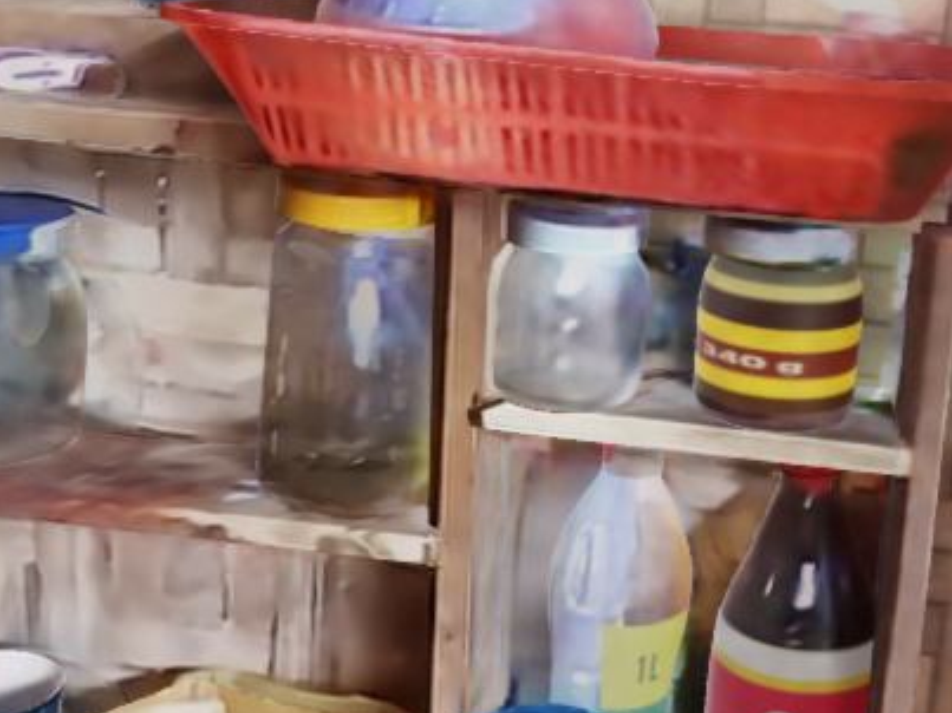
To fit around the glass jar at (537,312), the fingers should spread seventy millimetres.
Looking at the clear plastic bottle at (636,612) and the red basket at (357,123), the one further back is the clear plastic bottle.
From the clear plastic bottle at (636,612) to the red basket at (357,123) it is two hundred eighty-one millimetres.
